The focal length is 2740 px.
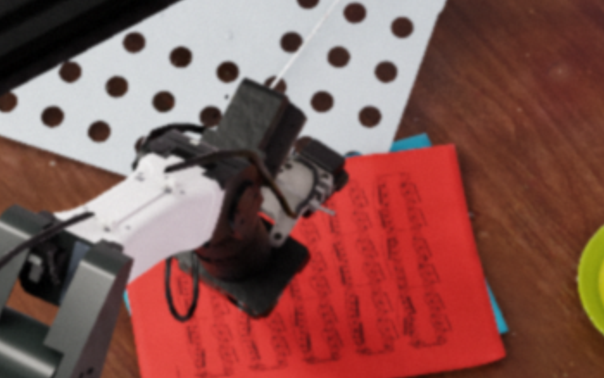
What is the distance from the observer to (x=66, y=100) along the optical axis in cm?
235.9

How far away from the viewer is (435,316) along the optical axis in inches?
89.30

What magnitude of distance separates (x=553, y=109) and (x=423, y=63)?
0.402 feet

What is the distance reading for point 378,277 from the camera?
7.503 ft

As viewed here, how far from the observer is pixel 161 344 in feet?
7.381

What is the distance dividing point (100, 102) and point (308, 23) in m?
0.192

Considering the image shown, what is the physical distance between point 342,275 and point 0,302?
562mm

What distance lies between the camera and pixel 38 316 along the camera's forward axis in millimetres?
2269

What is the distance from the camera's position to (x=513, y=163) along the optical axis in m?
2.363

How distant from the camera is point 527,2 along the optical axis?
2461mm

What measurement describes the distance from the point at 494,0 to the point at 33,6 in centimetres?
124.6

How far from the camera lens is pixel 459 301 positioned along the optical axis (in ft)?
7.470

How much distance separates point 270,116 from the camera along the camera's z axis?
2.035 m

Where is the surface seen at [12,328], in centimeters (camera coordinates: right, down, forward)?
(-18.8, 9.1, 178.0)

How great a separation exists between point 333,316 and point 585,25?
0.384 meters

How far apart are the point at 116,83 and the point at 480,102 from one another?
320mm

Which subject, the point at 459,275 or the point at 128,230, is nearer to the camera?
the point at 128,230

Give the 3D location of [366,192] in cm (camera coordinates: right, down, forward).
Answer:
(5.5, 0.3, 231.8)

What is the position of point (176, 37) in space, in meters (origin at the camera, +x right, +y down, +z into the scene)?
(-0.108, -0.132, 2.374)
